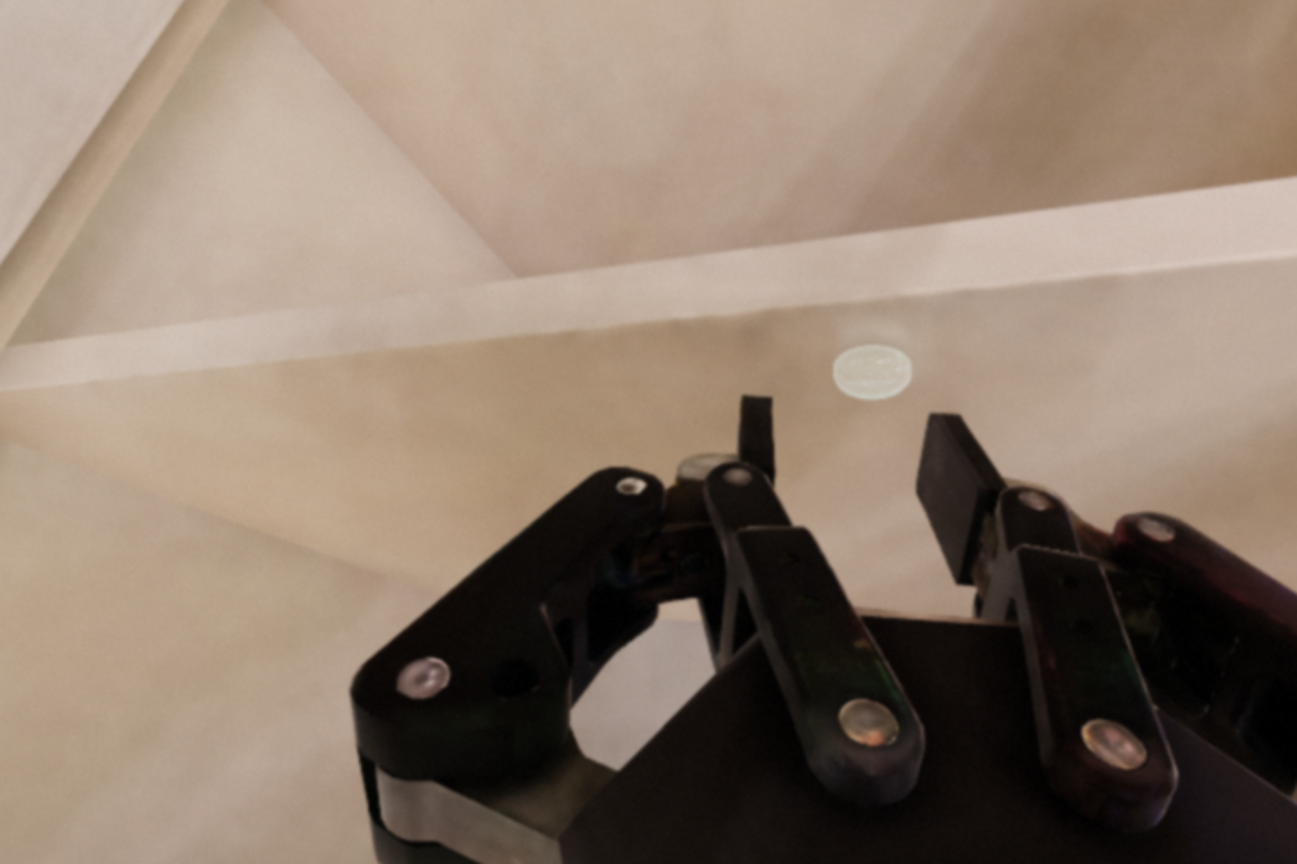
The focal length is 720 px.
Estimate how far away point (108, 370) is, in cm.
23.5
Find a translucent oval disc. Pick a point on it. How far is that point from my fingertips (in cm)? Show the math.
Where the fingertips would meet: pixel (845, 440), depth ≈ 17.4 cm
Translucent oval disc: pixel (875, 363), depth ≈ 17.4 cm
Forward = object depth − fingertip depth = 17.4 − 17.4 = 0.0 cm
Right of the fingertips ≈ 0.8 cm
Down from the fingertips ≈ -1.8 cm
Straight-line distance = √(forward² + right² + down²) = √(0.0² + 0.8² + (-1.8)²) = 2.0 cm
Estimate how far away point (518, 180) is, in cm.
54.8
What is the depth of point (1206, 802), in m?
0.07
